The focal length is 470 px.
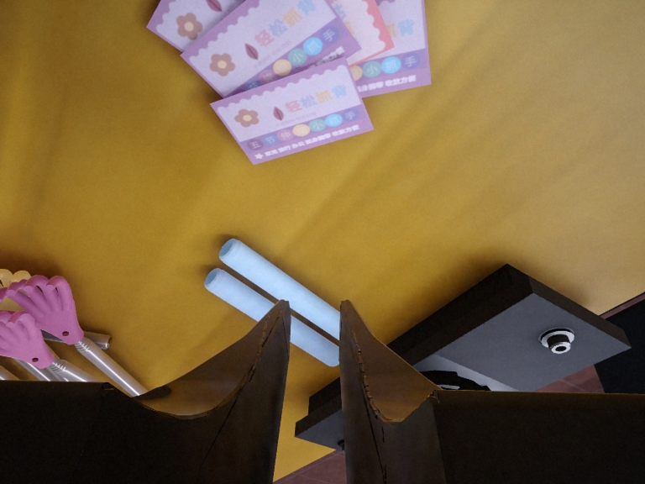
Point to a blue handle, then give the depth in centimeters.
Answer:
(242, 297), 25.0 centimeters

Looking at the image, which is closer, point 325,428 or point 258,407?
point 258,407

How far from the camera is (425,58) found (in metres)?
0.16

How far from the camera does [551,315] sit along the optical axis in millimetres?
219

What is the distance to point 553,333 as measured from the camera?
226mm

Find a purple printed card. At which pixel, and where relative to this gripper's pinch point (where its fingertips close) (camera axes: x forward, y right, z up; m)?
[279,117], offset (0.034, -0.014, 0.064)

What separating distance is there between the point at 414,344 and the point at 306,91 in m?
0.17

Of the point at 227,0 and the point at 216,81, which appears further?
the point at 216,81

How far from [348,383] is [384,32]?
0.11m

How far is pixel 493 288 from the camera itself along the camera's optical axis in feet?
0.78

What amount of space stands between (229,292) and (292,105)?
0.370ft

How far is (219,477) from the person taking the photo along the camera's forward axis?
6.8cm

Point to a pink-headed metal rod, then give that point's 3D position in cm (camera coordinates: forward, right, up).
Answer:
[62, 309], at (26.0, -14.5, -3.8)

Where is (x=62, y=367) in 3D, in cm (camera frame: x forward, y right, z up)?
(28.9, -16.1, -7.8)

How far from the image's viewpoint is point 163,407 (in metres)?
0.07

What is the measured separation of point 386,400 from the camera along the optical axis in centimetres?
7.2

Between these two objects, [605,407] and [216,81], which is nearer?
[605,407]

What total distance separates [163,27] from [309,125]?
2.38 inches

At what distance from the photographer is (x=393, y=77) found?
16.7 centimetres

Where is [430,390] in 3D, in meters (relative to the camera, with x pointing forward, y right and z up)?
(0.078, 0.018, -0.025)
